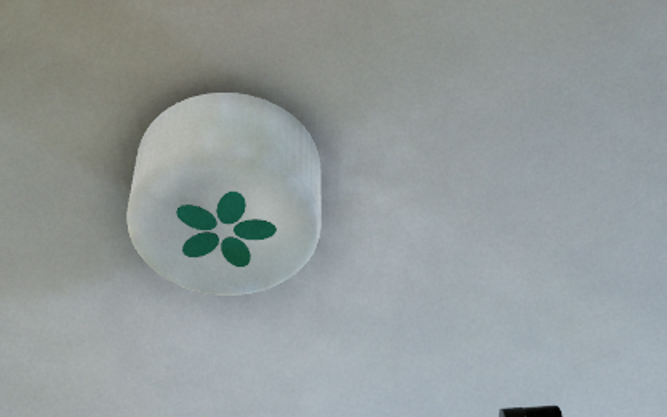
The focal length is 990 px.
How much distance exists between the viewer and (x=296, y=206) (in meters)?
0.147

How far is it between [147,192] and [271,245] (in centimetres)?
2.1

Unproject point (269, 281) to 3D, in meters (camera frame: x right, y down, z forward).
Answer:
(-0.010, 0.012, 0.157)

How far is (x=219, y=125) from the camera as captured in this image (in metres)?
0.145

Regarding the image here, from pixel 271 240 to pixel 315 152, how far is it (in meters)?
0.016

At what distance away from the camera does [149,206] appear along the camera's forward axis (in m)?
0.146

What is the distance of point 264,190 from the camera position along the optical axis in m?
0.145

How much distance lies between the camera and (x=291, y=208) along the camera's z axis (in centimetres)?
14.7

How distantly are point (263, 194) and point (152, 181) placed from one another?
0.016 meters

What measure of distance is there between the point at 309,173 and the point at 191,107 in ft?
0.067

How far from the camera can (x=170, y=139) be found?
0.146 metres

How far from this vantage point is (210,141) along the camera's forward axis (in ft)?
0.467

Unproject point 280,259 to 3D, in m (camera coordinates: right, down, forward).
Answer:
(-0.008, 0.008, 0.154)

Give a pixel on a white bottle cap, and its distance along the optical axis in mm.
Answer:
[237,202], 146 mm

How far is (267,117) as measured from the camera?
0.150 meters
